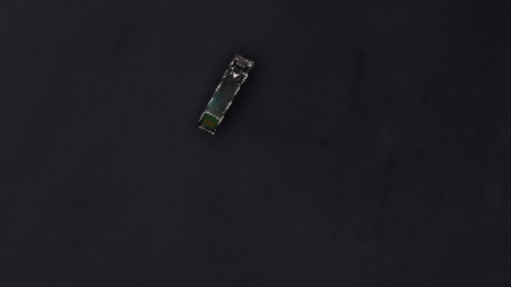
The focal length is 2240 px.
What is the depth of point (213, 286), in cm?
147.0
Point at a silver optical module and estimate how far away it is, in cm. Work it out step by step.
Pixel: (235, 76)
Edges: (206, 130), (245, 58)
Apparent size = √((245 − 206)² + (130 − 58)²) = 82 px
True size ≈ 5.6 cm
Distance = focal length × true size ÷ apparent size = 2240 × 5.6 ÷ 82 = 153.0 cm
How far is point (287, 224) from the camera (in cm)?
148.2
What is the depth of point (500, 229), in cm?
146.7
